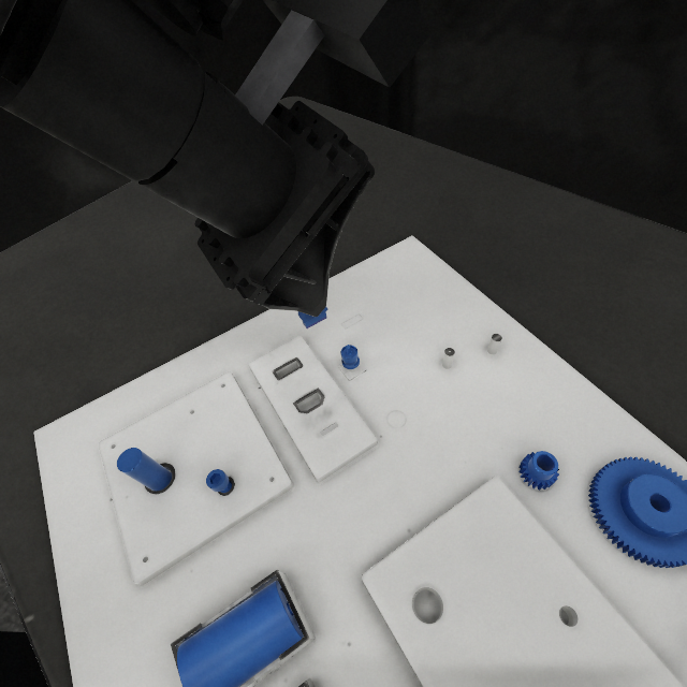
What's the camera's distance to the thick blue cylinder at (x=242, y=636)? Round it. 0.21 m
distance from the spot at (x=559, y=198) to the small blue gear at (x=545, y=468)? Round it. 0.32 m
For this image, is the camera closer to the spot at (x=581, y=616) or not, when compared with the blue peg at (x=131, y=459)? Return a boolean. True
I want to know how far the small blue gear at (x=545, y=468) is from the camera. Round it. 0.27 m
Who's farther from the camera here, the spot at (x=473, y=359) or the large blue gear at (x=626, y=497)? The spot at (x=473, y=359)
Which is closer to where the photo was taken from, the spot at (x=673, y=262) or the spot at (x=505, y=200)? The spot at (x=673, y=262)
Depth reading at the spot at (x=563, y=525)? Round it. 0.25 m
